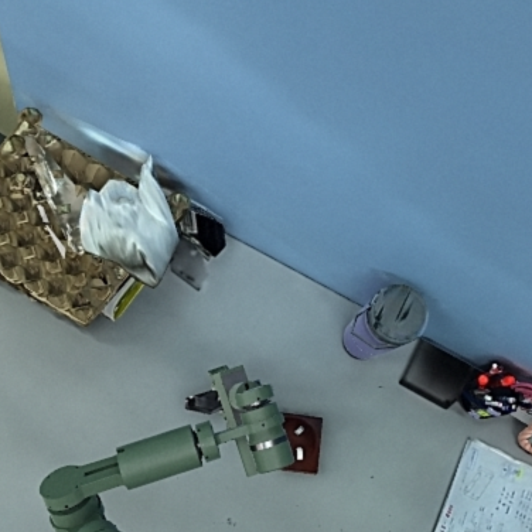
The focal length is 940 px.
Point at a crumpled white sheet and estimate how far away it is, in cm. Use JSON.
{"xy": [137, 242], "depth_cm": 157.8}
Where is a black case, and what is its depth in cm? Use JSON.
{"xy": [207, 235], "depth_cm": 174.8}
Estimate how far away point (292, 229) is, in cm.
161.9
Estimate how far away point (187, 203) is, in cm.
165.7
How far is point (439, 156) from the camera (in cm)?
114.5
